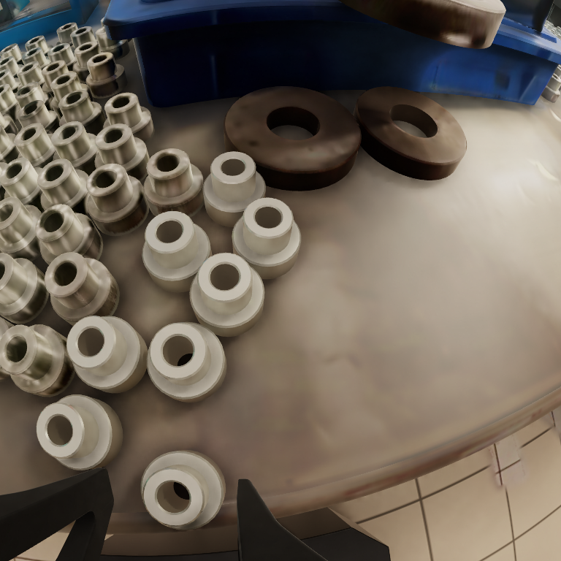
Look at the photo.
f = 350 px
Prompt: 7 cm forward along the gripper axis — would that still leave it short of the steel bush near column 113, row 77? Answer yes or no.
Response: yes

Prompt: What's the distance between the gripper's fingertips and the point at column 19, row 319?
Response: The point at column 19, row 319 lies roughly 10.6 cm from the fingertips.

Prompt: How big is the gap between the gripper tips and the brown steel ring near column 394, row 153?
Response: Measured at the fingertips, my distance to the brown steel ring near column 394, row 153 is 18.5 cm.

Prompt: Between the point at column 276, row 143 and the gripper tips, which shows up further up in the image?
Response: In the image, the point at column 276, row 143 appears further up.

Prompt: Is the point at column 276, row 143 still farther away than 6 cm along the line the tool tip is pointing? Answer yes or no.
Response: yes

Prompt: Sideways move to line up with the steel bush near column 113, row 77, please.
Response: Compared with the fingertips, the steel bush near column 113, row 77 sits off to the side by 7.1 cm to the left.

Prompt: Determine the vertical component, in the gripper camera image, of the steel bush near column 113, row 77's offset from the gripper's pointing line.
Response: The tool-frame vertical offset from the gripper line to the steel bush near column 113, row 77 comes out to 19.2 cm up.

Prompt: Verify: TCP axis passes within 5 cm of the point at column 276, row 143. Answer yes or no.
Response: no

